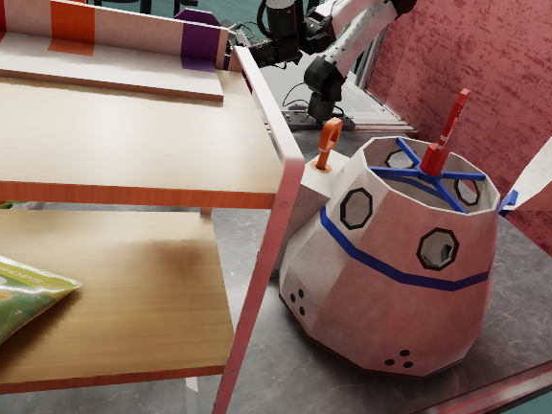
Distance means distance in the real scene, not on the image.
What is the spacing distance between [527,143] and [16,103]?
1.014 metres

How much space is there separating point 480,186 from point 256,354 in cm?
37.1

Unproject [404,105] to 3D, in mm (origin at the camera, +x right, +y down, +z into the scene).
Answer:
(373, -292, 1375)

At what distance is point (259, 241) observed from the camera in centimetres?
79.2

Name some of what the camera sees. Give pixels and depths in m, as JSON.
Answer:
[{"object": "capsule", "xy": [424, 306], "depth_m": 0.551}, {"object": "red handle", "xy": [431, 159], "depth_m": 0.576}, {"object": "key", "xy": [329, 129], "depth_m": 0.624}]

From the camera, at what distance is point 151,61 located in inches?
16.12

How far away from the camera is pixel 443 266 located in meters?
0.539

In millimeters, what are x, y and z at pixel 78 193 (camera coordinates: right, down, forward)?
(-107, -8, 266)

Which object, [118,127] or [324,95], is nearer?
[118,127]

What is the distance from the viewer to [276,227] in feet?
1.018

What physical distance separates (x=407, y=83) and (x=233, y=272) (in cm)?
89.4

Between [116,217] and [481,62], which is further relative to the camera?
[481,62]

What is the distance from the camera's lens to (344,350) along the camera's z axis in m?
0.593

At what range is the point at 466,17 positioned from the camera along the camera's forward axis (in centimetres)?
115.4

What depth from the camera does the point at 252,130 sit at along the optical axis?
0.360 metres

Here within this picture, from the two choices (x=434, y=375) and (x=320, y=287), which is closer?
(x=320, y=287)

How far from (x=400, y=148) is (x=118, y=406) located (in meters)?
0.481

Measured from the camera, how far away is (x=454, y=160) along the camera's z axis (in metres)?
0.663
